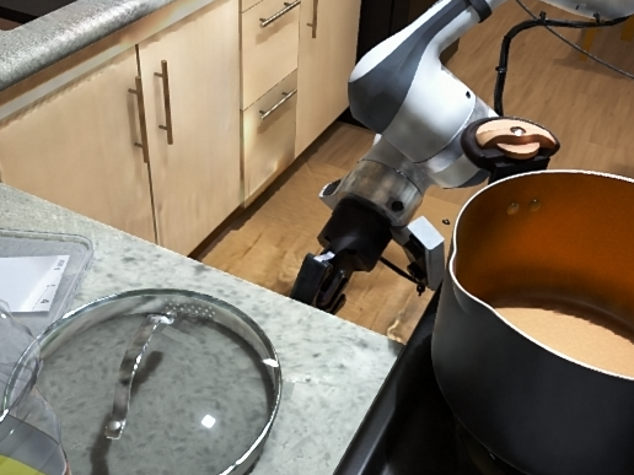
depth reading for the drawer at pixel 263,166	2.11 meters.
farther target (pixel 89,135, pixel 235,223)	Pixel 235,223.
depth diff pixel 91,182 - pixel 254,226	-0.79 meters.
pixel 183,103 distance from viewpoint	1.63 meters.
